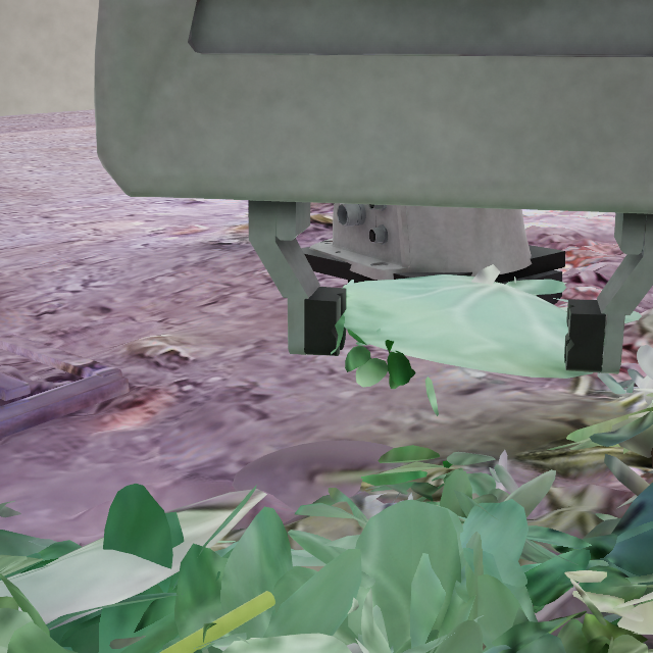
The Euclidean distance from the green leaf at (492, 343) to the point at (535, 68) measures 0.083 m.
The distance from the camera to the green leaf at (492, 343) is 0.295 m.
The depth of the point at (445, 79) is 0.254 m.
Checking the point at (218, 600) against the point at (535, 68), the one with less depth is the point at (535, 68).
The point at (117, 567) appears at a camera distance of 0.399 m.
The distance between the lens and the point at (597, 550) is 0.414 m.
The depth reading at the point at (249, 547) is 0.411 m.
